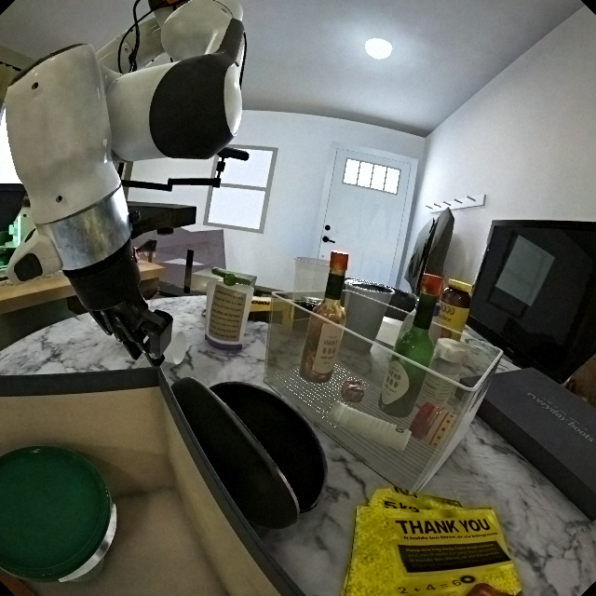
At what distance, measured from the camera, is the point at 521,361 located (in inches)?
31.94

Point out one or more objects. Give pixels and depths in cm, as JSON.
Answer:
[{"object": "green sauce bottle", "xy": [423, 345], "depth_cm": 29.9}, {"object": "clear plastic bin", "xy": [377, 412], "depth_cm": 23.1}, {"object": "white food pouch", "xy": [225, 305], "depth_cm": 43.0}, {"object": "flat yellow packet", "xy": [394, 558], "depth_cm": 13.7}, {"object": "small green plastic tub", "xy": [67, 503], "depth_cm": 8.3}]

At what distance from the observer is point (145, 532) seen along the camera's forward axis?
129mm

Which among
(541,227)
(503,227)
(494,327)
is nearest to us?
(541,227)

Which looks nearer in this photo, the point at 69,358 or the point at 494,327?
the point at 69,358

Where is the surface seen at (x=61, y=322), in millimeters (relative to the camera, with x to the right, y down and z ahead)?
(-432, 45, 390)

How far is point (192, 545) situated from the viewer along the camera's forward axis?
5.17 inches

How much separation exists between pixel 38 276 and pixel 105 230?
80 mm

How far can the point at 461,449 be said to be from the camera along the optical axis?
268 mm

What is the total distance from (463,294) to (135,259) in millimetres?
648

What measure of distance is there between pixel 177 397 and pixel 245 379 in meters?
0.178

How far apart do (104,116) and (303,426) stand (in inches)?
11.92

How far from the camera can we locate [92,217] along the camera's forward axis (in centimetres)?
16.9

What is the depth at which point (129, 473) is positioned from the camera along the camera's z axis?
0.502ft

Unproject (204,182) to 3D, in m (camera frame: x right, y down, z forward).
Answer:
(-0.347, -0.430, 0.950)

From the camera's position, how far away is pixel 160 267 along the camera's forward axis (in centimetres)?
69.8

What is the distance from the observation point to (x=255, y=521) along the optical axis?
14.5 cm

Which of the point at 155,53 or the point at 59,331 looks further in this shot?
the point at 155,53
